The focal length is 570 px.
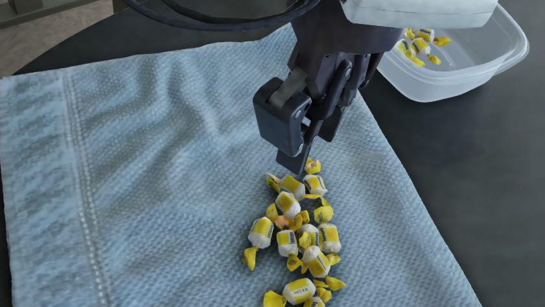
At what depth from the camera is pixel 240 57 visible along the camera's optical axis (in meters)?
0.584

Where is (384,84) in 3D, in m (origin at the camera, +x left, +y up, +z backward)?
(-0.119, 0.073, -0.599)

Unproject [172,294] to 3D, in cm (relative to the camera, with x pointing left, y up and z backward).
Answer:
(7.4, -10.4, -41.8)

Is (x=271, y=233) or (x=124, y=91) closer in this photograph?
(x=271, y=233)

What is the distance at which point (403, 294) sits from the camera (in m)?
0.442

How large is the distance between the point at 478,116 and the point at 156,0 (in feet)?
1.219

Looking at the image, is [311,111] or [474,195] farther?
[474,195]

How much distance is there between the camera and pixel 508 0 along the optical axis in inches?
28.78

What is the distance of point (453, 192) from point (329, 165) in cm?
11.9

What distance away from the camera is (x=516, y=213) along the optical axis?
1.687ft

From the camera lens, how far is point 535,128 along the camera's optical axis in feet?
1.928

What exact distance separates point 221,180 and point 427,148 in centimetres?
20.7

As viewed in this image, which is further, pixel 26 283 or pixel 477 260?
pixel 477 260

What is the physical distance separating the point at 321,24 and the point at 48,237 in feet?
0.887

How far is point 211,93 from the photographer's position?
547 millimetres

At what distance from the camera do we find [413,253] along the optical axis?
464 mm

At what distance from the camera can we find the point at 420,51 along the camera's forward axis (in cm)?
62.5
